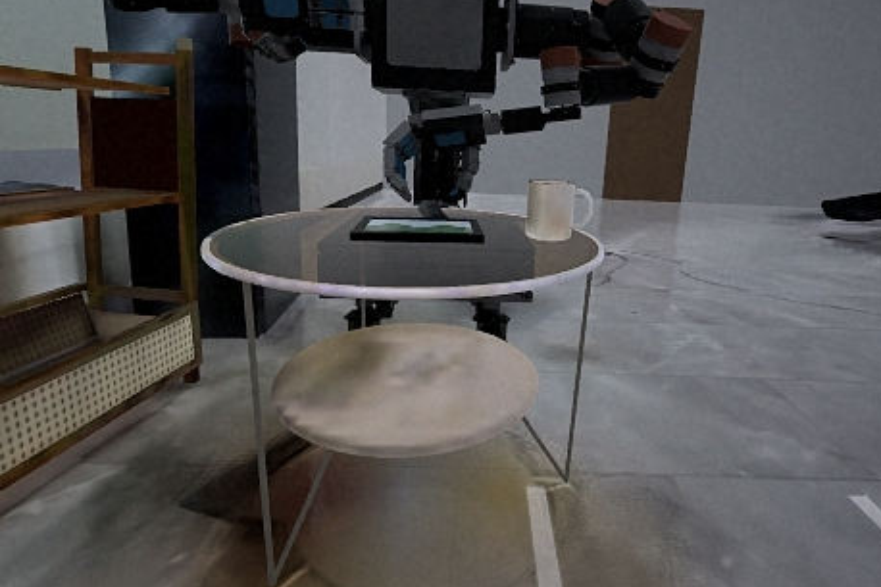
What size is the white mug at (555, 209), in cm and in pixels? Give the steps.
Real size ≈ 10.6 cm
Endpoints: (527, 209), (591, 209)
Size in the image = 591 - 527 = 64 px
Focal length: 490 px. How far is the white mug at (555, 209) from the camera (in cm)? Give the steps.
Distance from the camera = focal length × real size / size in the image = 490 × 10.6 / 64 = 81.2 cm
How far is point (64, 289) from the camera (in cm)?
111.5
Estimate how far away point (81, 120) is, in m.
1.115
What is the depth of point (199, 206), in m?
1.358
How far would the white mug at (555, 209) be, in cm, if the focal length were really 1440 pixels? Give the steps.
Distance from the camera = focal length × real size / size in the image = 1440 × 10.6 / 64 = 238.5 cm
